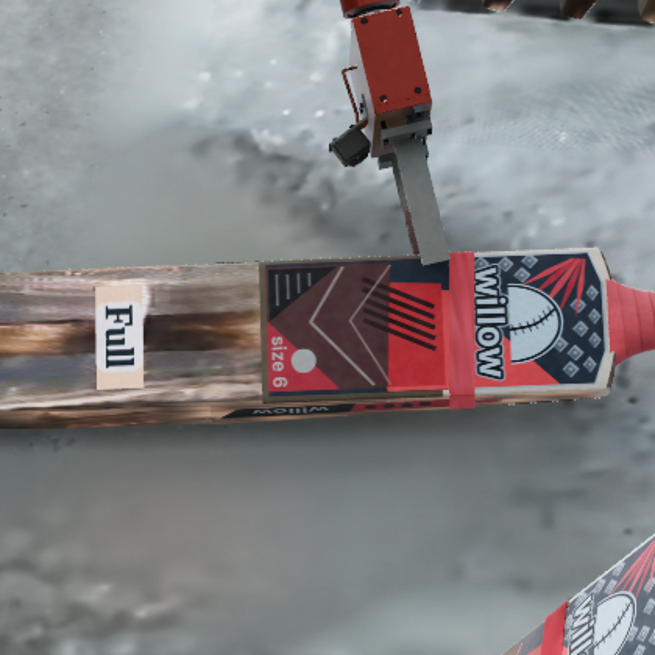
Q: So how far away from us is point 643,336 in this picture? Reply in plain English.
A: Its depth is about 3.40 metres.
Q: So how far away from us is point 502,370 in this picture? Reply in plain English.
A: Its depth is about 3.39 metres.
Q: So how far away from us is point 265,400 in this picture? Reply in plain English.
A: Its depth is about 3.39 metres.
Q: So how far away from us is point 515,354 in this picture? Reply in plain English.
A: Its depth is about 3.40 metres.
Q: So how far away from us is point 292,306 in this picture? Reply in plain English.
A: Its depth is about 3.42 metres.
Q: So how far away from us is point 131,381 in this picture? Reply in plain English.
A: Its depth is about 3.40 metres.
